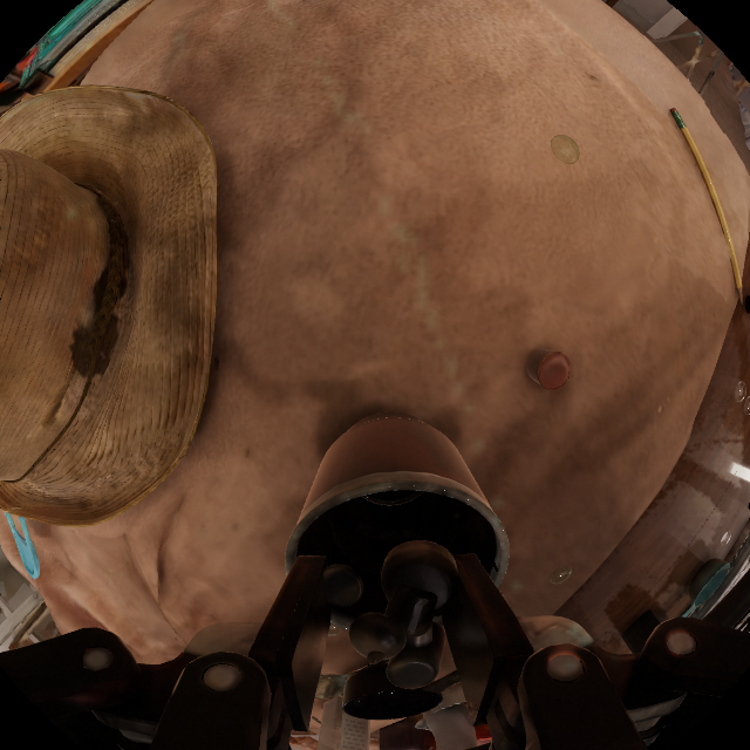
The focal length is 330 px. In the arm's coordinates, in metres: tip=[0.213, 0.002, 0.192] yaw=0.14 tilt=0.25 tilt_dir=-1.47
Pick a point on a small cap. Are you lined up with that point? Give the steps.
Small cap: at (547, 363)
Going straight down, the gripper lands at: (382, 442)
Gap right in the image ≈ 0.083 m
Gap up in the image ≈ 0.044 m
Image right, in the arm's axes = (cos(yaw), sin(yaw)) = (cos(0.14), sin(0.14)) = (0.990, 0.140)
Image up, in the arm's axes = (-sin(yaw), cos(yaw)) = (-0.140, 0.990)
Move = gap right * image right + gap up * image up = 0.083 * (0.990, 0.140) + 0.044 * (-0.140, 0.990) = (0.076, 0.055) m
New position = tip + move = (0.213, 0.002) + (0.076, 0.055) = (0.289, 0.057) m
Length of the move = sqrt(0.076^2 + 0.055^2) = 0.094 m
Lined up (within 0.02 m)? 0.094 >= 0.02, so no
